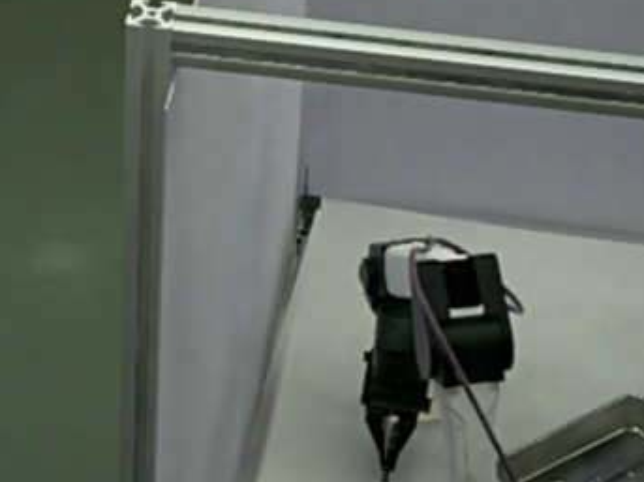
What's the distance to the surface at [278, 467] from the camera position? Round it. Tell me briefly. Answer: Roughly 14 ft.
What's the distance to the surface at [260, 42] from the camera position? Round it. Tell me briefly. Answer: Roughly 11 ft.
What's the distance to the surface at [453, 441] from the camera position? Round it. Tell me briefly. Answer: Roughly 13 ft.
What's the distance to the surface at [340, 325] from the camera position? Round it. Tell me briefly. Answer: Roughly 15 ft.
